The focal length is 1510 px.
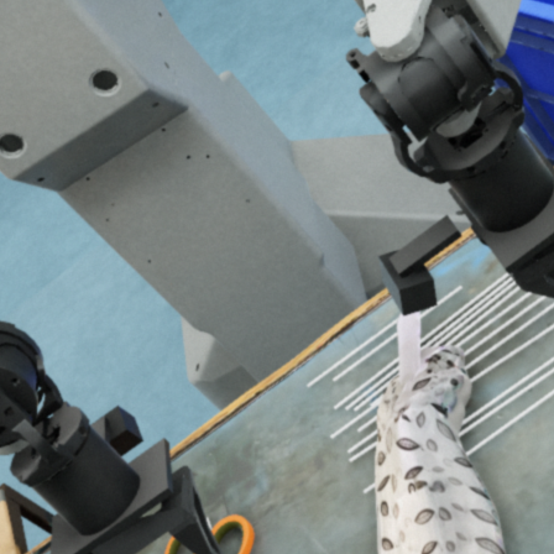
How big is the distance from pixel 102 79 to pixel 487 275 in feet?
1.882

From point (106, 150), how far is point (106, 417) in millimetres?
532

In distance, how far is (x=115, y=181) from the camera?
5.369ft

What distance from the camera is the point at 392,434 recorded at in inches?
40.96

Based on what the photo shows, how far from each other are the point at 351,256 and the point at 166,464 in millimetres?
894

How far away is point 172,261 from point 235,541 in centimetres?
62.9

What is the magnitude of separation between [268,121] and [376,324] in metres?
0.890

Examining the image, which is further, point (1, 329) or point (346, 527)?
point (346, 527)

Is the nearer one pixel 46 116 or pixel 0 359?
pixel 0 359

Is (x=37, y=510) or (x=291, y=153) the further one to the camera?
(x=291, y=153)

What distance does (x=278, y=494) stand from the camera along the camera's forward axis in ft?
3.733

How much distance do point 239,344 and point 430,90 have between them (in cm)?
94.7

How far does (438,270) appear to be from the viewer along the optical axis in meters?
1.192

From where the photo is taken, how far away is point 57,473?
3.261ft

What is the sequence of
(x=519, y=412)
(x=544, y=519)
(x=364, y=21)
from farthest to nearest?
(x=519, y=412)
(x=544, y=519)
(x=364, y=21)

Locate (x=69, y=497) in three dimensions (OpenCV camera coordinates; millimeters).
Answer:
(-138, 147, 1001)

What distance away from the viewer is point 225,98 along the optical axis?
5.640ft

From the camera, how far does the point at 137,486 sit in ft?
3.367

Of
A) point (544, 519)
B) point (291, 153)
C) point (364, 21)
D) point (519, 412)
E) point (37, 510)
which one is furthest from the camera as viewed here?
point (291, 153)

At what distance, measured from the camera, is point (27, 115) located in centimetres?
150.0

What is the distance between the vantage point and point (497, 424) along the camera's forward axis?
1.054 m

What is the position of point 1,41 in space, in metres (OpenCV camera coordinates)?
(-0.263, -0.225, 1.444)

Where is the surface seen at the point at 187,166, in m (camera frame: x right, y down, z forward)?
(-0.097, -0.120, 1.635)
